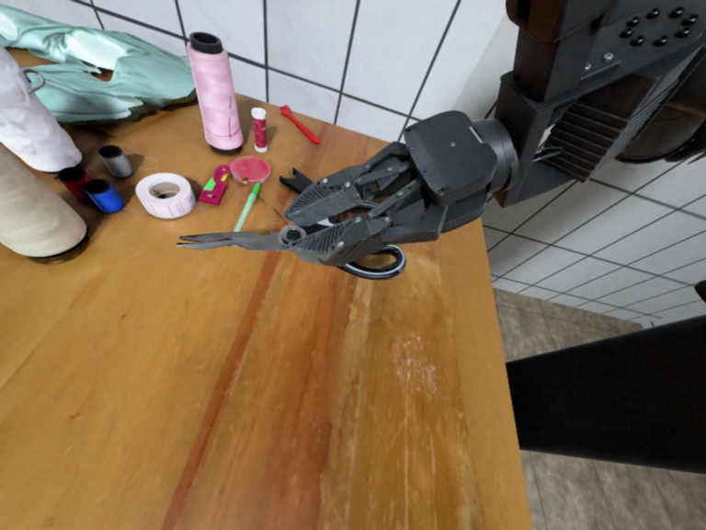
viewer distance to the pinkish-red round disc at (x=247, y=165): 0.361 metres
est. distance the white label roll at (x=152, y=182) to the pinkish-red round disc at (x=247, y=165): 0.120 metres
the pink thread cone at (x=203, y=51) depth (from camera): 0.275 metres
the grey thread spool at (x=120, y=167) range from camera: 0.296 metres
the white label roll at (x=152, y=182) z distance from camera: 0.289 metres
